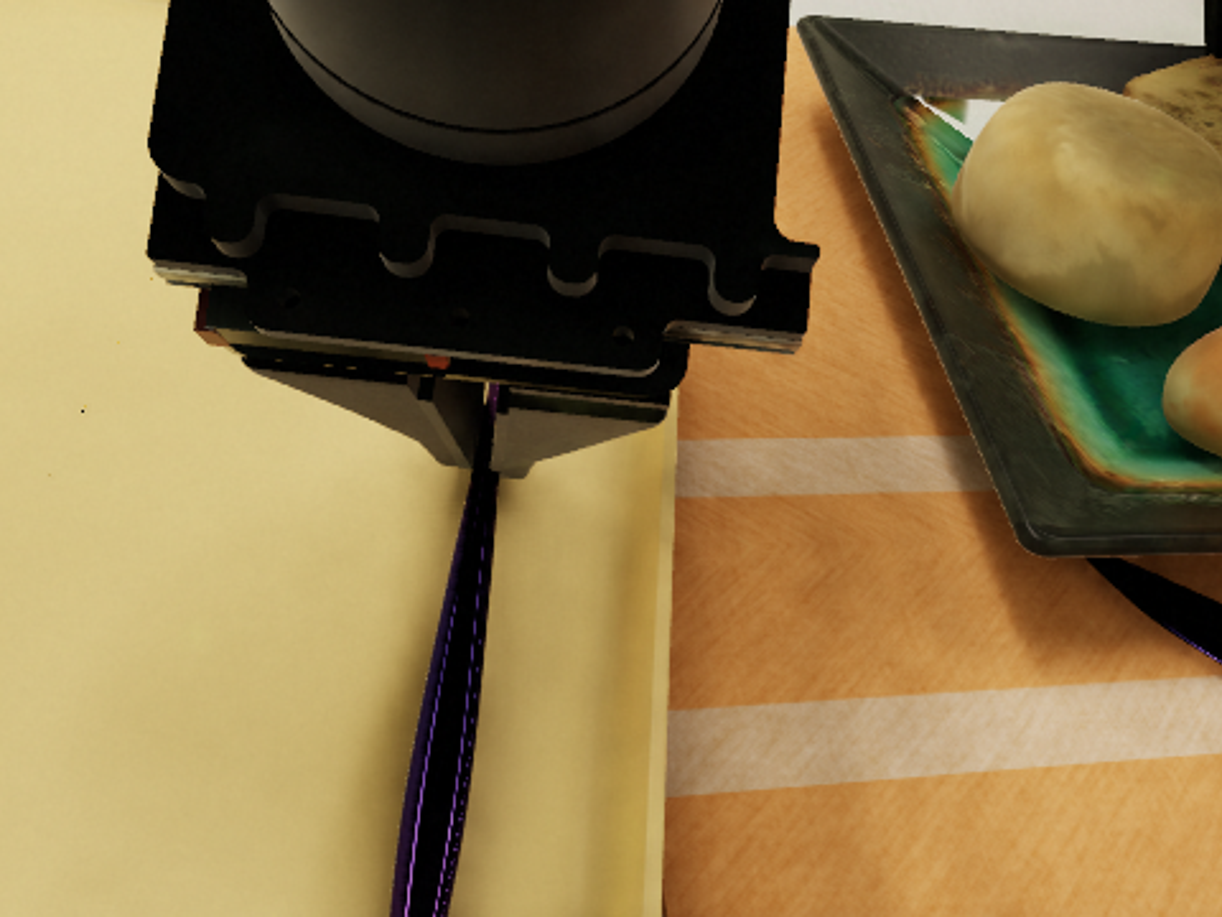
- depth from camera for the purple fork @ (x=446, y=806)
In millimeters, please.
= 204
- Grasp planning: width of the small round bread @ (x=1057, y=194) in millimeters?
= 64
